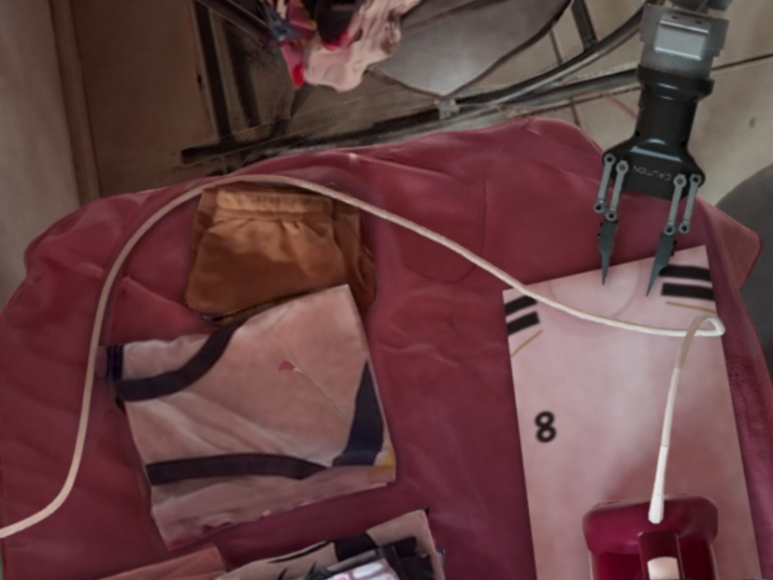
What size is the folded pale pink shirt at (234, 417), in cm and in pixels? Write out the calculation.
Physical size ≈ 22.1 cm
Endpoints: (135, 447), (375, 376)
Apparent size = √((375 - 135)² + (447 - 376)²) = 250 px
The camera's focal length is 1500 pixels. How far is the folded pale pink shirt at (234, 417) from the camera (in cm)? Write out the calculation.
Depth = focal length · physical size / apparent size = 1500 · 22.1 / 250 = 132.6 cm
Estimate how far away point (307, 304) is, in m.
1.363
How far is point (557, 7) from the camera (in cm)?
177.1
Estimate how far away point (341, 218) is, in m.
1.391
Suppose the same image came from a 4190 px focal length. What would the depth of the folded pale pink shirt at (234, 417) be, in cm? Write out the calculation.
Depth = focal length · physical size / apparent size = 4190 · 22.1 / 250 = 370.4 cm
